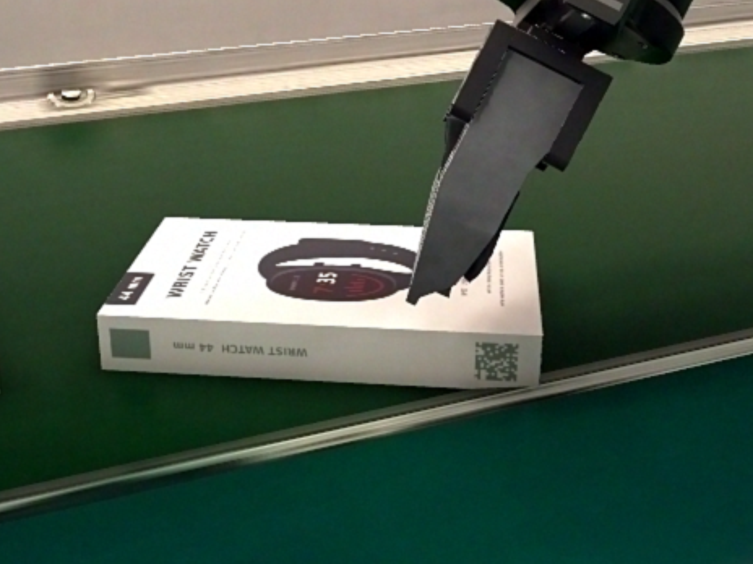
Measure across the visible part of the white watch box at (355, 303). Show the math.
Real size ≈ 16.2 cm
Endpoints: (110, 294), (540, 311)
Size in pixels = √((540 − 110)² + (311 − 294)²) = 430 px
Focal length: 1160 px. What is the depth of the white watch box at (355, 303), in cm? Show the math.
Distance = focal length × real size / size in pixels = 1160 × 16.2 / 430 = 43.7 cm
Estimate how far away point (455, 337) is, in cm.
41.3
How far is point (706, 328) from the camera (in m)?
0.47
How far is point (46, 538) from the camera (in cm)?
33.6
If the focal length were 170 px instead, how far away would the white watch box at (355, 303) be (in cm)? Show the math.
Distance = focal length × real size / size in pixels = 170 × 16.2 / 430 = 6.4 cm
